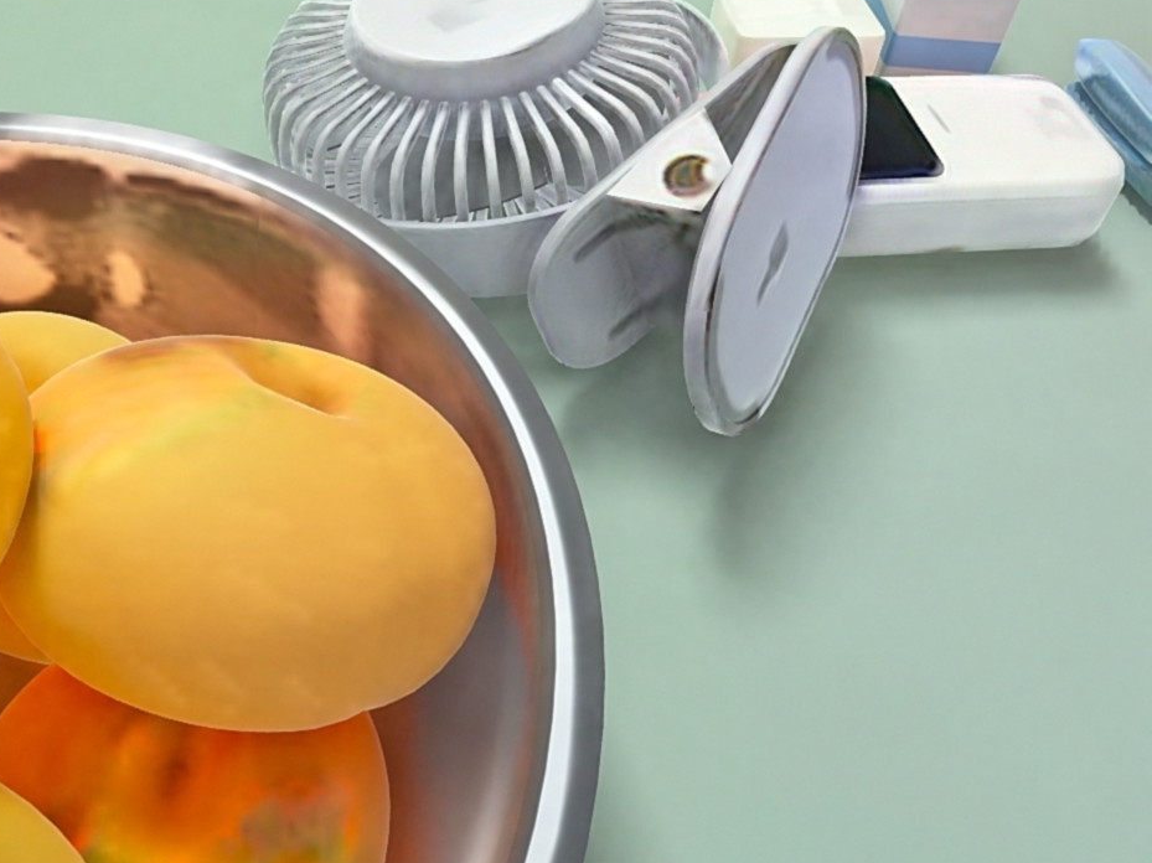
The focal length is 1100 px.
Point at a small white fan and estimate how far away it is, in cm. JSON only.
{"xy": [486, 94], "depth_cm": 32.3}
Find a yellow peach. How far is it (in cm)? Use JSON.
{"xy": [376, 561], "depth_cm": 16.5}
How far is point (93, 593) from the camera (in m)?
0.16
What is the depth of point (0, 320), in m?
0.25
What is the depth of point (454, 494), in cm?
18.3
